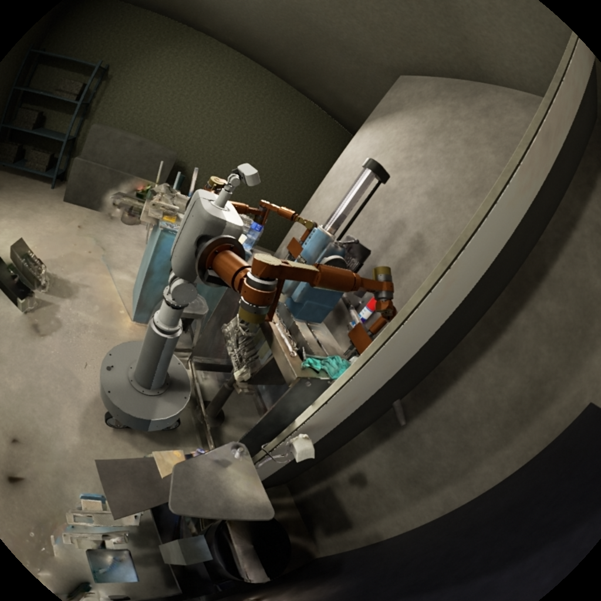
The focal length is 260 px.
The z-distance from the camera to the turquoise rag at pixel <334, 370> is one thousand one hundred thirteen millimetres.
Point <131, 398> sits one thousand ninety-three millimetres from the camera.
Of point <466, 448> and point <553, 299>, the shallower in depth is point <553, 299>.
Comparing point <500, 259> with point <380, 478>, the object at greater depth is point <380, 478>.
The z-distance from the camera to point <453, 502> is seven hundred seventy-four millimetres.
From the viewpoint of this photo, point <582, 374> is five hundred forty-three millimetres away.
